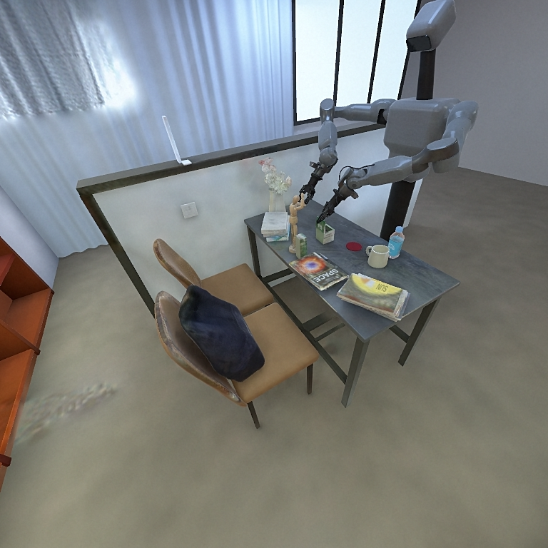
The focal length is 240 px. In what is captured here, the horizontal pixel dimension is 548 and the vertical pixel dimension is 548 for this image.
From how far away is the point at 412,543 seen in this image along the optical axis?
1.01m

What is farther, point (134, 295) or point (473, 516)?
point (134, 295)

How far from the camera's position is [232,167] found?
149.8 centimetres

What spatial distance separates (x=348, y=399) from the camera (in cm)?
134.5

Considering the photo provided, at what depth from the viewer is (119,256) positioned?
4.713ft

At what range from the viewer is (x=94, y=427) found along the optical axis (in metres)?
1.44

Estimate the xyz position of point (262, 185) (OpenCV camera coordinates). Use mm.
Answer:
(-81, -607, 1666)

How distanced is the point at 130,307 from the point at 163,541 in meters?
1.65

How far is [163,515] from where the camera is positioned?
3.700 ft

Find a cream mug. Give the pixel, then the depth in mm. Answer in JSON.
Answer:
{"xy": [379, 260], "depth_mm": 1181}

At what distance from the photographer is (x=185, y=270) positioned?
1.49 metres

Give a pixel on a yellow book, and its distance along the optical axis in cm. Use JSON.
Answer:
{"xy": [367, 297], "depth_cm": 92.2}

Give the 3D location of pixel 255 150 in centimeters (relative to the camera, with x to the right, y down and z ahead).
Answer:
(-11.8, -76.7, 150.6)

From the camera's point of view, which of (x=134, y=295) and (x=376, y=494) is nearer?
(x=376, y=494)

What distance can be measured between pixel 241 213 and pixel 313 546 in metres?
1.76

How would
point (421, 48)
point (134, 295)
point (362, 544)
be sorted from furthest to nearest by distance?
point (134, 295) → point (421, 48) → point (362, 544)

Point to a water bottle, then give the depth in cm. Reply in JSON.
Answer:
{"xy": [394, 252], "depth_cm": 122.9}

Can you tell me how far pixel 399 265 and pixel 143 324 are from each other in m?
1.97

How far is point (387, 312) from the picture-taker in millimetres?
869

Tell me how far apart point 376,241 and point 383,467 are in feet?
3.83
